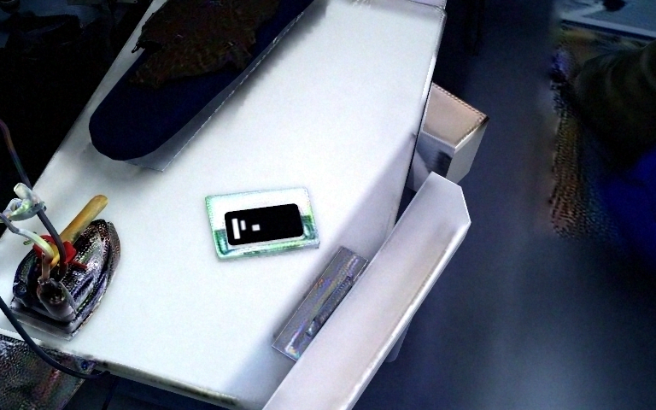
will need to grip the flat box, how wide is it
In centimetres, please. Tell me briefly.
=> The width across the flat box works out to 21 cm.
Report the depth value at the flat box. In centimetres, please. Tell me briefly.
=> From the viewpoint of this photo, the flat box is 140 cm away.
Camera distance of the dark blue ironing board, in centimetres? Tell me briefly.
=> The dark blue ironing board appears at a camera distance of 134 cm.
